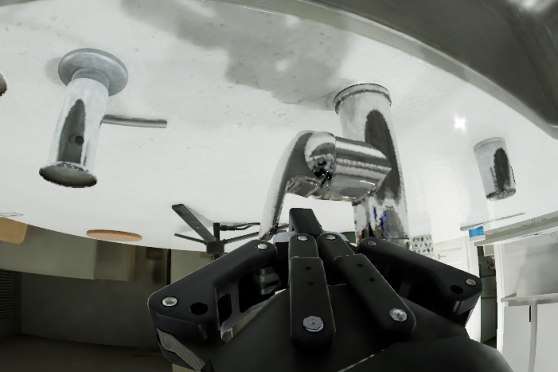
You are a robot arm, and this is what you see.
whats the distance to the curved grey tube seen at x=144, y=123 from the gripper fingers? 15.9 centimeters
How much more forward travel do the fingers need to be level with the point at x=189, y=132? 11.7 centimeters
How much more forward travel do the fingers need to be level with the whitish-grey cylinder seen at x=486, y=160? 10.1 centimeters
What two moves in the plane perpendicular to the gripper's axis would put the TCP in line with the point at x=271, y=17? left: 1.7 centimeters, then up: 11.8 centimeters
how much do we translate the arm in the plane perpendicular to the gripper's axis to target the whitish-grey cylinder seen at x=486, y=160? right: 24.3 centimeters, then up: 2.6 centimeters
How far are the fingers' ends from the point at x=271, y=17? 12.0 centimeters
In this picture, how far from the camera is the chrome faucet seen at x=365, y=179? 17.5 centimeters
